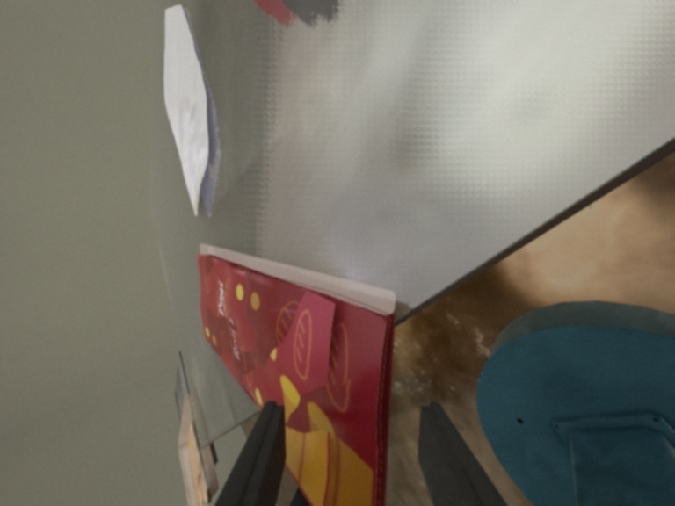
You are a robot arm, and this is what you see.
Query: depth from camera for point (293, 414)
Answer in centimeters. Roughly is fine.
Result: 12 cm
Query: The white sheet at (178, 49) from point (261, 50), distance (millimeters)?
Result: 243 mm
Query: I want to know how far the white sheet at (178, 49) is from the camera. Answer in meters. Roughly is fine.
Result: 0.27 m
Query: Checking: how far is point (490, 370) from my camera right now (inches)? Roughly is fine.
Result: 23 in
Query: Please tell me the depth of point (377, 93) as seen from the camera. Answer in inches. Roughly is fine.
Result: 3 in
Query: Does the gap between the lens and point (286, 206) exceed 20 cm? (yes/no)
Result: no
